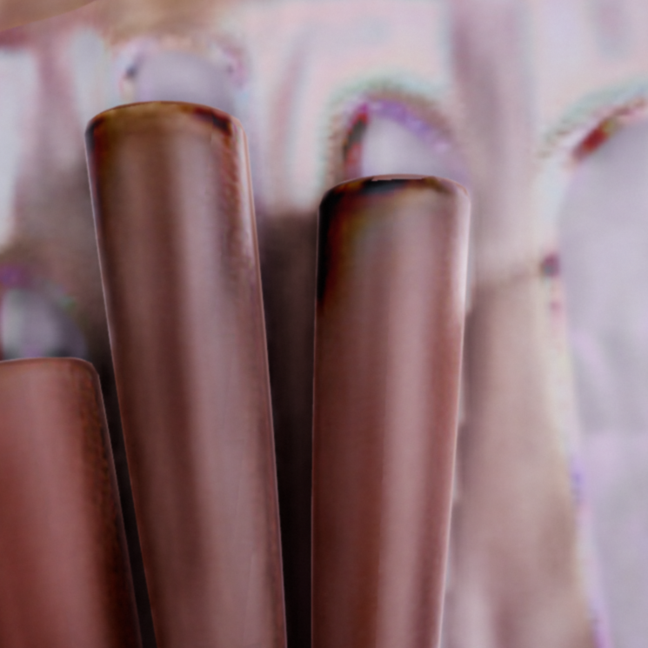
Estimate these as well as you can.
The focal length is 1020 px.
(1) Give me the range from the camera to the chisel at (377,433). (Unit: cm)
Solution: roughly 12.6 centimetres
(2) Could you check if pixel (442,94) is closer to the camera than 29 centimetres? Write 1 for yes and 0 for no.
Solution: 1
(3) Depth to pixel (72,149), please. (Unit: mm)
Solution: roughly 153 millimetres
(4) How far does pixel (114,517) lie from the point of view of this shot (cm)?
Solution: roughly 14.6 centimetres
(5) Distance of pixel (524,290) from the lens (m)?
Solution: roughly 0.140 metres
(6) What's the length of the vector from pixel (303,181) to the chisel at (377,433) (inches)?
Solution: roughly 1.5 inches
